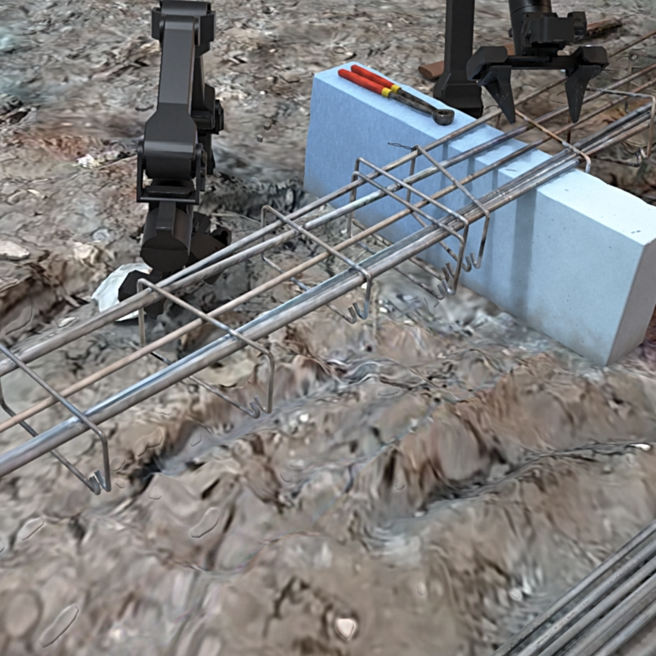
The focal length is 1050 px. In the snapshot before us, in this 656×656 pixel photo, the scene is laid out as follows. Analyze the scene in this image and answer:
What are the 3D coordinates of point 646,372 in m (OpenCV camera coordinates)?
(0.436, 0.061, 1.434)

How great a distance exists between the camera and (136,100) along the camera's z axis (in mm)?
1956

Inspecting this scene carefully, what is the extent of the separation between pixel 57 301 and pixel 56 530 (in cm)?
42.7

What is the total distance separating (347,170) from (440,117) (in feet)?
0.654

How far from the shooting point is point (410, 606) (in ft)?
3.660

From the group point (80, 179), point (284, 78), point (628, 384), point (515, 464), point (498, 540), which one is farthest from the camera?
point (284, 78)

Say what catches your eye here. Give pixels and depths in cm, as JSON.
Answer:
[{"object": "red handled pliers", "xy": [377, 82], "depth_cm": 161.3}]

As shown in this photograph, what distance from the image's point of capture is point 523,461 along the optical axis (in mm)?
1313

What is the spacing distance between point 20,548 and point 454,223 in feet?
2.092

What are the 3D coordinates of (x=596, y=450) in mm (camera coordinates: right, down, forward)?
(338, 155, 1325)

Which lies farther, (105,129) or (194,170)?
(105,129)

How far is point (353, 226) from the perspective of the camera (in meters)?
1.675

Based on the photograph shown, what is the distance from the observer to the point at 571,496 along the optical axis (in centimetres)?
125.5

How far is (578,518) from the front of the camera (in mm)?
1237

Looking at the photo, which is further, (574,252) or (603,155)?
(603,155)

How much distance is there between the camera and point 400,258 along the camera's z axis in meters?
1.240

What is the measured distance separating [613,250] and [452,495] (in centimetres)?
38.0

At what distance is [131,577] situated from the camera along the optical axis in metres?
1.124
